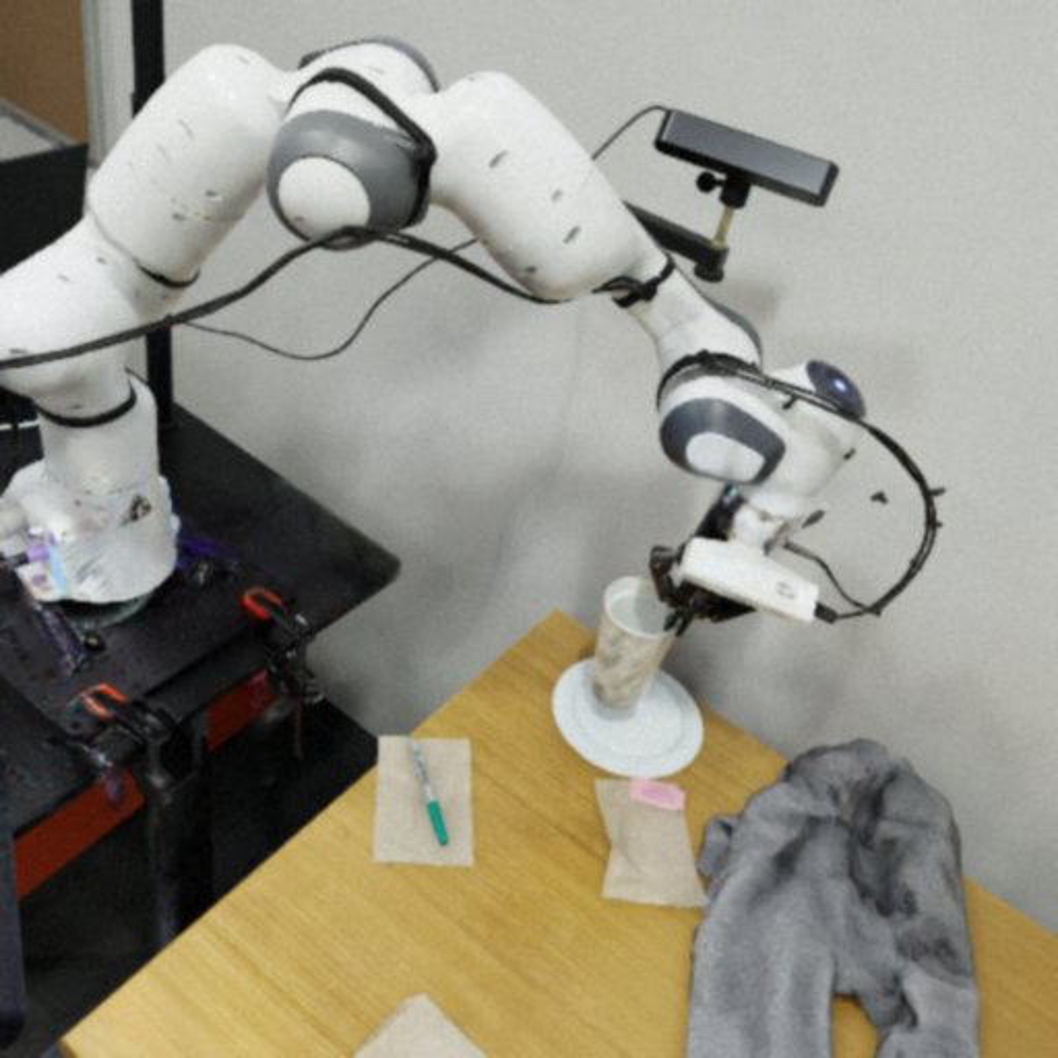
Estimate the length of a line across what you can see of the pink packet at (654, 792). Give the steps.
True span ~ 6.1 cm
Opposite edges: (632, 786), (683, 801)
Apparent span = sqrt((683 - 632)**2 + (801 - 786)**2) = 53 px
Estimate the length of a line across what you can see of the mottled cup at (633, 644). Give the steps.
True span ~ 7.6 cm
Opposite edges: (599, 627), (660, 658)
Apparent span = sqrt((660 - 599)**2 + (658 - 627)**2) = 68 px
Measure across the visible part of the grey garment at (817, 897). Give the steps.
True span ~ 29.1 cm
Opposite edges: (705, 897), (966, 897)
Apparent span = 966 - 705 = 261 px
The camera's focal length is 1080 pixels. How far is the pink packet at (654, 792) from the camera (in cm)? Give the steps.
Distance from the camera = focal length * true span / apparent span = 1080 * 6.1 / 53 = 124.3 cm
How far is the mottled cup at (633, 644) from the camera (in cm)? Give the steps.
Distance from the camera = focal length * true span / apparent span = 1080 * 7.6 / 68 = 120.7 cm
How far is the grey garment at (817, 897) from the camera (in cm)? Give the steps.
Distance from the camera = focal length * true span / apparent span = 1080 * 29.1 / 261 = 120.4 cm
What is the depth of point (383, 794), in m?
1.166
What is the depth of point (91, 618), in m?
1.199
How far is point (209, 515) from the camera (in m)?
1.377
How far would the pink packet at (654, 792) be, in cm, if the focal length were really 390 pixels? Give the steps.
Distance from the camera = focal length * true span / apparent span = 390 * 6.1 / 53 = 44.9 cm
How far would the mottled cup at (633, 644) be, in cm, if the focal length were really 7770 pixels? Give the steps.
Distance from the camera = focal length * true span / apparent span = 7770 * 7.6 / 68 = 868.4 cm
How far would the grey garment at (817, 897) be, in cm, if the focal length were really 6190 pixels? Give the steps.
Distance from the camera = focal length * true span / apparent span = 6190 * 29.1 / 261 = 690.1 cm
